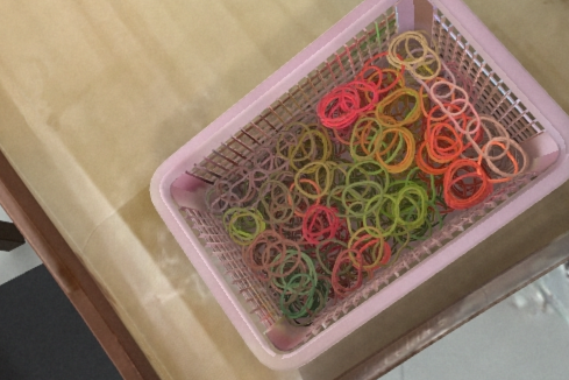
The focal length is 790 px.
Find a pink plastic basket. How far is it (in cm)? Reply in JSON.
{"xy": [182, 185], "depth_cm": 55.8}
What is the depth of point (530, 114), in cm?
53.1
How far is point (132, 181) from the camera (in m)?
0.624
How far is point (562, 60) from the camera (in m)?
0.529
